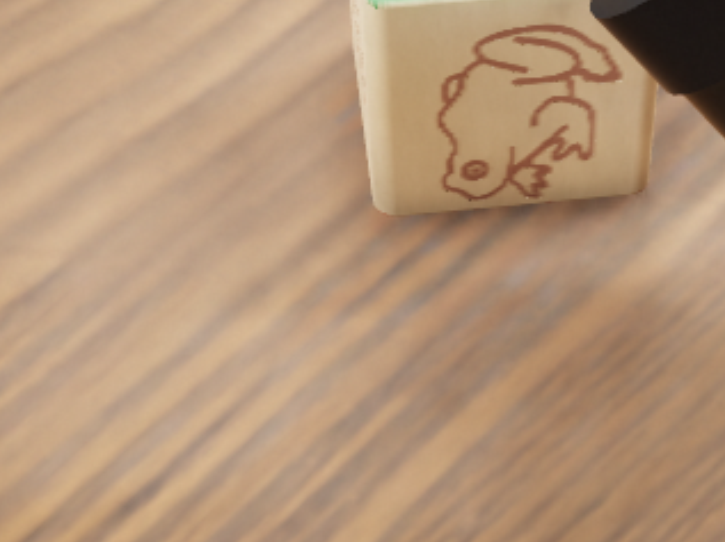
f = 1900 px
[request] Say the depth of the point at (97,309). [centimetres] Tell me briefly.
[reply] The depth is 19.8cm.
[request] Tell me how far it is between the point at (499,330) and the point at (682,431). [centimetres] Tell me briefly.
[reply] 2.1cm
[request] Report the depth value at the point at (499,330). [centimetres] Tell me briefly.
[reply] Depth: 19.4cm.
